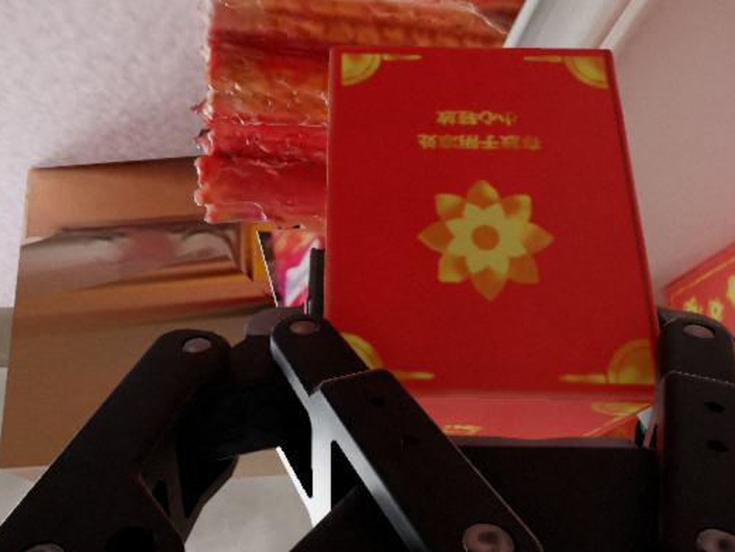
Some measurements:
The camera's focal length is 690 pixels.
Looking through the camera, the spot at pixel <261, 159> is about 37.4 inches away.
Measured from the camera, the farther of the spot at pixel <396, 483> and the spot at pixel <347, 211> is the spot at pixel <347, 211>.
Relative to the camera, the spot at pixel <352, 356> sits at a depth of 4.5 inches.
A straight line from the spot at pixel <352, 356> to the spot at pixel <504, 404> would be 1.4 inches long.
